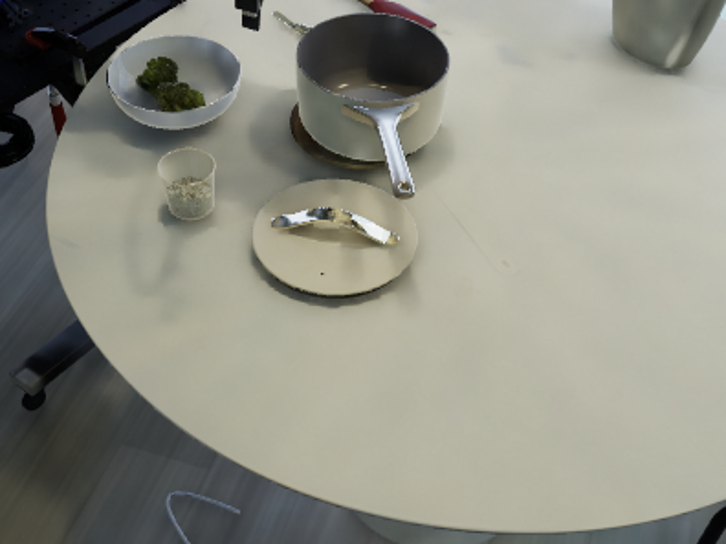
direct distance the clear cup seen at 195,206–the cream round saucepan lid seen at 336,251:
0.19 m
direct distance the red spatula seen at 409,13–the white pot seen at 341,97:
0.39 m
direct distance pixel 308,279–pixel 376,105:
0.24 m
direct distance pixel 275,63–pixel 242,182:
0.27 m
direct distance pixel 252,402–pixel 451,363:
0.22 m
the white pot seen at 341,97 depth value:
1.22 m
